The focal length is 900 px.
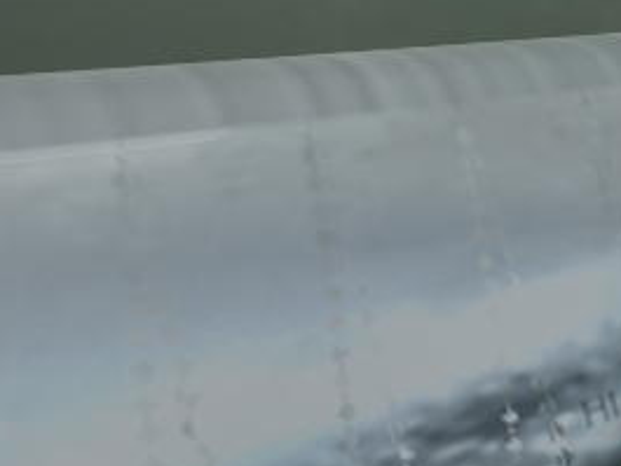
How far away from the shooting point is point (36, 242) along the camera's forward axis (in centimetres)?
8.2

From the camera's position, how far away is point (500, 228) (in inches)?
3.97

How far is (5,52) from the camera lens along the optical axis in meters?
0.223

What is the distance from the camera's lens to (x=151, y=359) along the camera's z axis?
8.3cm

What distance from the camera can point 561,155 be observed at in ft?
0.352

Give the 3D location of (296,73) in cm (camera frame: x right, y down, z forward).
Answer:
(-0.1, -1.7, 10.0)

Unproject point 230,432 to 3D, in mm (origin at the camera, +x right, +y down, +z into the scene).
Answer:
(-7, 19, 83)

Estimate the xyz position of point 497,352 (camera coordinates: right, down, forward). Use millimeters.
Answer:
(21, 13, 96)

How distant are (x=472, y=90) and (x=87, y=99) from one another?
4.3 cm

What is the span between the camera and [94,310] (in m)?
0.082

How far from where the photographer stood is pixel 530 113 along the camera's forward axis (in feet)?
0.352

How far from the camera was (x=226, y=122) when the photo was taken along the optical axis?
9.2 centimetres

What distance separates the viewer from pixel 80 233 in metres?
0.084
